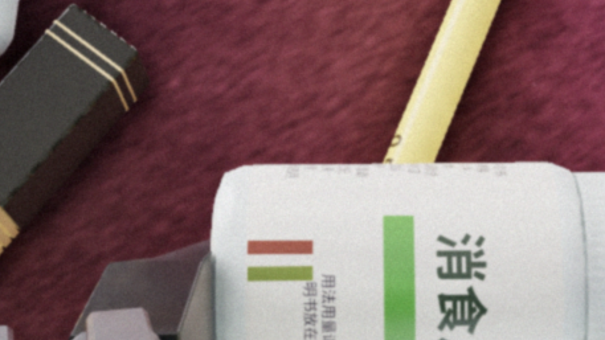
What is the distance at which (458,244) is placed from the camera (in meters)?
0.205

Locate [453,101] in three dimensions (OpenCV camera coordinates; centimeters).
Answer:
(3.0, -1.4, 30.8)

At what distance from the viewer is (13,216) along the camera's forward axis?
11.95 inches

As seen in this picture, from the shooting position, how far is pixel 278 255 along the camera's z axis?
205mm

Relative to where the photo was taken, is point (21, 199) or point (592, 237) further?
point (21, 199)

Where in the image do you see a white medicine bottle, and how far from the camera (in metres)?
(348,246), 0.205 metres

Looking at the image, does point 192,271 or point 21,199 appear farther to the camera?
point 21,199

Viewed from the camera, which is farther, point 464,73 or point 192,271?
point 464,73

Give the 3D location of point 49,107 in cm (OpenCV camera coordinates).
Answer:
(-4.8, -1.2, 30.1)

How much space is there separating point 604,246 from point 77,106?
12.9cm

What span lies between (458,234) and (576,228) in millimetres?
16

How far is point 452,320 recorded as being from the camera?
0.204 metres

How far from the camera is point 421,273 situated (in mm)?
204

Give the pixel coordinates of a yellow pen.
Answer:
(430, 110)

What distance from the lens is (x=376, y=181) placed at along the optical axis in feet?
0.696

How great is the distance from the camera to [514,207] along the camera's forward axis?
207 millimetres

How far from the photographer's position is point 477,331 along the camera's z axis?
20.4cm

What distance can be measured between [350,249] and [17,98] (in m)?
0.117

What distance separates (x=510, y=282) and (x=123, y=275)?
0.050m
